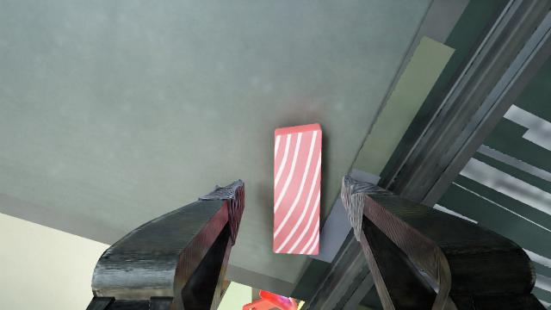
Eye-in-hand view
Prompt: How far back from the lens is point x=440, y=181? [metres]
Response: 0.139 m

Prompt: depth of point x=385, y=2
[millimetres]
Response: 124 mm

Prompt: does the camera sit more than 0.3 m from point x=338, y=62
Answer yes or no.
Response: no

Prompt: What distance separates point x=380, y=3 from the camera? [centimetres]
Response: 12.4 cm

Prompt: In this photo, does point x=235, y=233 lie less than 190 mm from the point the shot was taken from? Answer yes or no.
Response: yes

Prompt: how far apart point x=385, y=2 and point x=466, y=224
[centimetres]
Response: 9.5 cm

